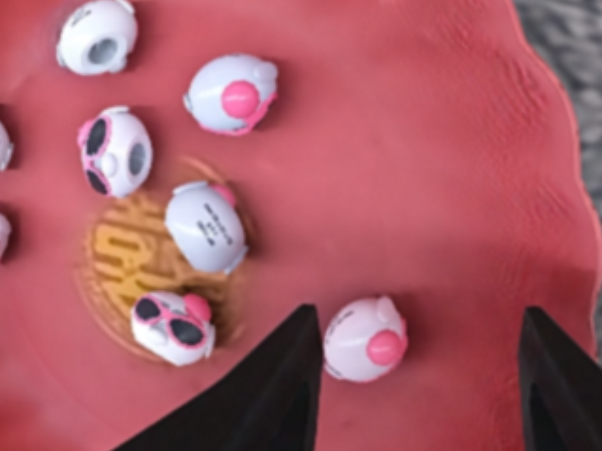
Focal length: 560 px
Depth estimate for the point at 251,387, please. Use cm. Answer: 8 centimetres or so.
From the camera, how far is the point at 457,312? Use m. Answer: Estimated at 0.16 metres.
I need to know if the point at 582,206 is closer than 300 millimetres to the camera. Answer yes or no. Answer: yes
